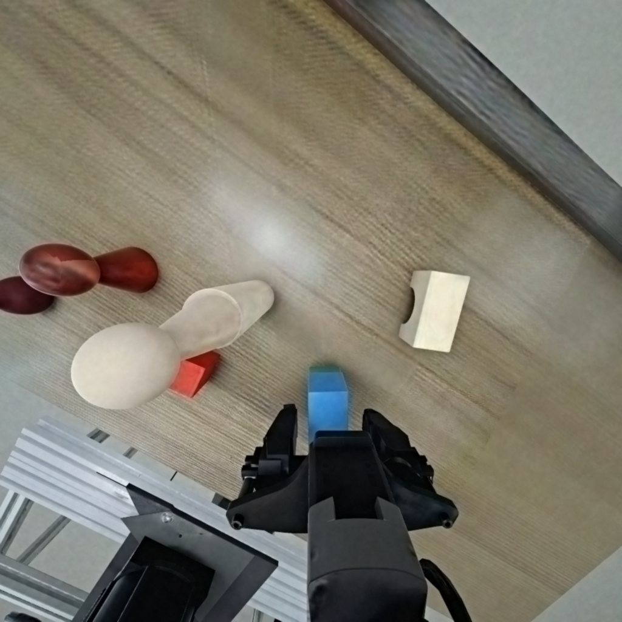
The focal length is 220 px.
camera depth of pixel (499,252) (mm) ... 185
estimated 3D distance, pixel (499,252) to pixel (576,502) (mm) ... 285
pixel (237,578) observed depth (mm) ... 245
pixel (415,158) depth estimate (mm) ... 172
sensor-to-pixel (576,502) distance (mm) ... 232
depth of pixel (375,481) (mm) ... 75
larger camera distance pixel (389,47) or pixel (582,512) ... pixel (582,512)
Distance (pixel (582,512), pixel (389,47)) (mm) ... 480
